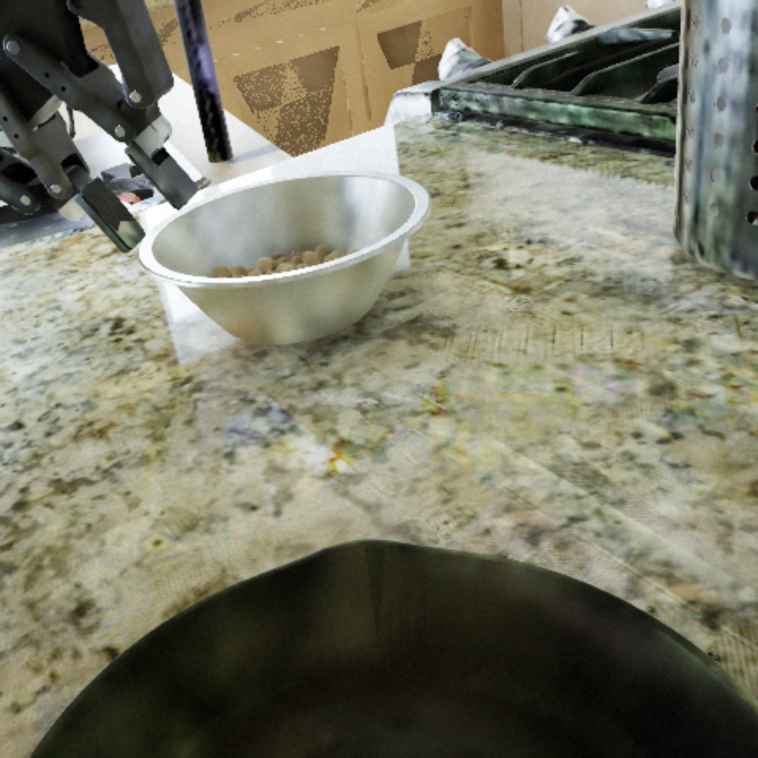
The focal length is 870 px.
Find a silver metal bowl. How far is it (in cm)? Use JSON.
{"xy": [243, 215], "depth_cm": 46.6}
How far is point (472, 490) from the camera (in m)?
0.291
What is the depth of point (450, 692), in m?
0.217
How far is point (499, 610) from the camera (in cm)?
21.6
